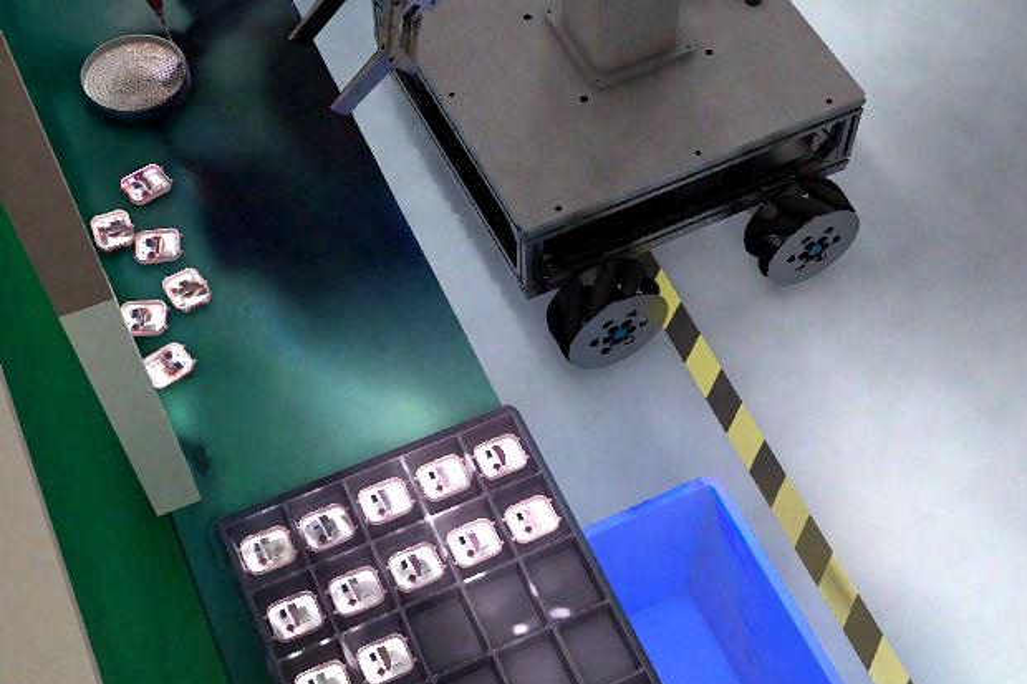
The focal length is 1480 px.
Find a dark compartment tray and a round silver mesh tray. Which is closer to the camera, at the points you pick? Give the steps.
Dark compartment tray: at (477, 616), depth ≈ 134.8 cm
Round silver mesh tray: at (164, 86), depth ≈ 167.0 cm
Compare the depths: 134.8 < 167.0
Closer: dark compartment tray
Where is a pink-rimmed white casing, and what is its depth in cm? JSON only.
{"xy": [489, 459], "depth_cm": 144.5}
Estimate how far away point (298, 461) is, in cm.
144.0
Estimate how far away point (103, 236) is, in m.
1.561
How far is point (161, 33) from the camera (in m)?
1.725
